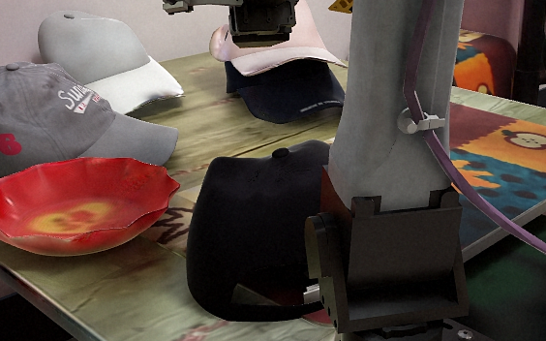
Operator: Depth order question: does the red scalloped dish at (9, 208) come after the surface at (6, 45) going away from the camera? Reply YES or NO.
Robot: NO
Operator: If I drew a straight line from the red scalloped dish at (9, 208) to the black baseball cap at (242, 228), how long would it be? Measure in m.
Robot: 0.306 meters
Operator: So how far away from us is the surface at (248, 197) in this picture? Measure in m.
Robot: 0.617 meters
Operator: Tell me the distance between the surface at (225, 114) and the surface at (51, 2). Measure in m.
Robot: 0.362 meters
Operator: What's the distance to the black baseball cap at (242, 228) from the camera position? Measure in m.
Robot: 0.601 meters
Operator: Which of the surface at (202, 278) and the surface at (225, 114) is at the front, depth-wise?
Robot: the surface at (202, 278)
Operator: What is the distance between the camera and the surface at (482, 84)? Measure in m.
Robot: 1.699 meters
